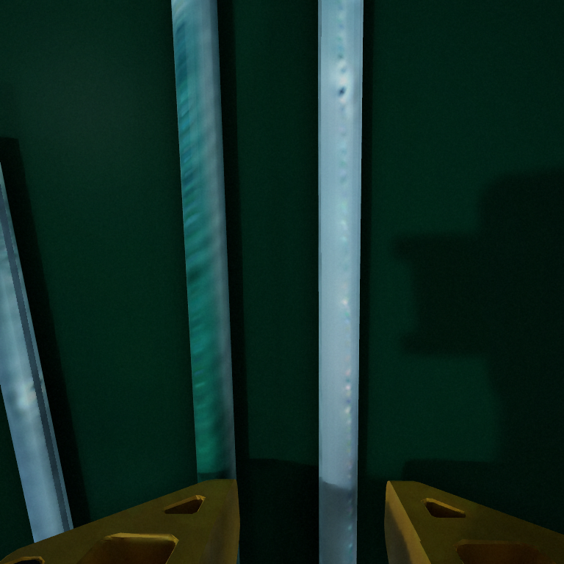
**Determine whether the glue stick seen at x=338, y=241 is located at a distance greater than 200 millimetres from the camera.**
No.

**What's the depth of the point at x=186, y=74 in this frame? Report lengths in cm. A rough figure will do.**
8 centimetres.

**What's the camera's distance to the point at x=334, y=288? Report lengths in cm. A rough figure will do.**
9 centimetres.

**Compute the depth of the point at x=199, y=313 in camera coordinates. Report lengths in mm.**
88 millimetres.

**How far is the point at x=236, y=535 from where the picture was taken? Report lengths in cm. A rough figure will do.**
9 centimetres.

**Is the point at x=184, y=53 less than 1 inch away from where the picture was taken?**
No.

